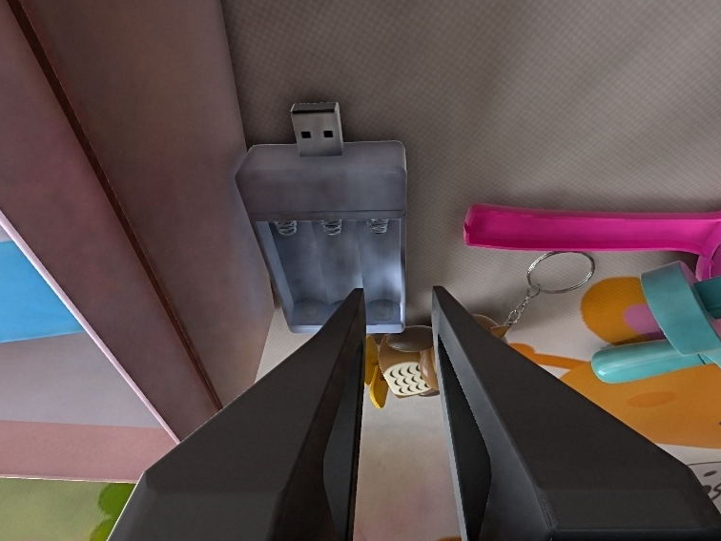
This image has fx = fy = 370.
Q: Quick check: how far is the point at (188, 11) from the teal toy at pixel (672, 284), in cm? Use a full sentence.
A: The Euclidean distance from the point at (188, 11) to the teal toy at pixel (672, 284) measures 15.1 cm.
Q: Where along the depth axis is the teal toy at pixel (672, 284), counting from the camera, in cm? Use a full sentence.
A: The range from the camera to the teal toy at pixel (672, 284) is 11.4 cm.
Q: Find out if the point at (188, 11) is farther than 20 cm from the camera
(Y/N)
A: N
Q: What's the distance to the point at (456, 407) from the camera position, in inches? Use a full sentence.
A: From the viewpoint of this photo, the point at (456, 407) is 3.8 in away.
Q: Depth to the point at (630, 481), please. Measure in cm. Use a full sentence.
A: The distance between the lens and the point at (630, 481) is 4.1 cm.
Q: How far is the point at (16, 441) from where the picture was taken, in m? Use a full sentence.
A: In this image, the depth of the point at (16, 441) is roughly 0.128 m.
